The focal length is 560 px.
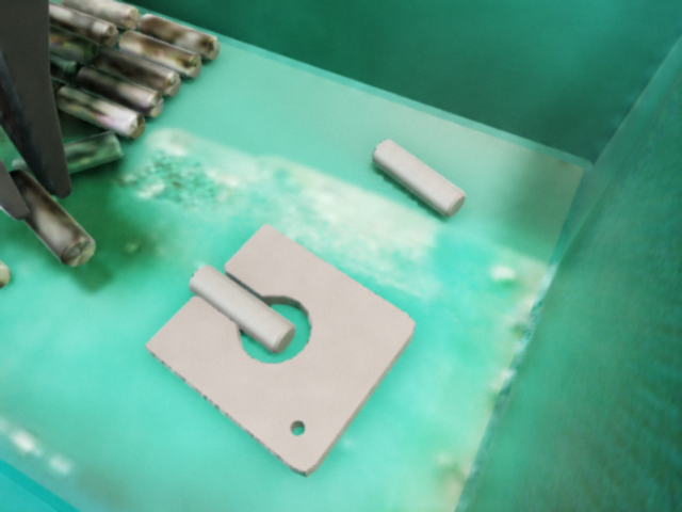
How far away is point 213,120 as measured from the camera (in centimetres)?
20.2

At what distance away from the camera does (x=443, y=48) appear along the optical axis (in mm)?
180

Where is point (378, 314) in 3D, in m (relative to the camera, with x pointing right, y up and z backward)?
(0.010, -0.016, -0.153)

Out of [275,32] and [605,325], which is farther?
[275,32]

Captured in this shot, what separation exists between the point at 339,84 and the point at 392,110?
0.078 feet

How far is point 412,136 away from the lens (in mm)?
196

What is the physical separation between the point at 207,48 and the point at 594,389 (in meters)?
0.184

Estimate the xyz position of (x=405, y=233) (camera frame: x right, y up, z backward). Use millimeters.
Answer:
(20, 7, -175)

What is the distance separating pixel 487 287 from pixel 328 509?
0.076 metres

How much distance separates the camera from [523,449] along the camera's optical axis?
0.345 ft

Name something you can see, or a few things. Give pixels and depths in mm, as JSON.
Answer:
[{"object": "metal pin", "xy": [101, 149], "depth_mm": 184}, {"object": "gray pin", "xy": [277, 331], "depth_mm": 147}, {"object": "slotted metal plate", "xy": [327, 362], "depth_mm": 146}]

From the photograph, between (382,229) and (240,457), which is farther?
(382,229)

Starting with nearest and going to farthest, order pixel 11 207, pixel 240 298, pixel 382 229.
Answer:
1. pixel 11 207
2. pixel 240 298
3. pixel 382 229

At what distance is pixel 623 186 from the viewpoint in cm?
12.6

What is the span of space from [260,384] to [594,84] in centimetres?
12.9

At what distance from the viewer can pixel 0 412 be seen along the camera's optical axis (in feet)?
0.484

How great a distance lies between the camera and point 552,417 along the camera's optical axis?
0.096 m

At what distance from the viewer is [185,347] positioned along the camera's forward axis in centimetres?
14.8
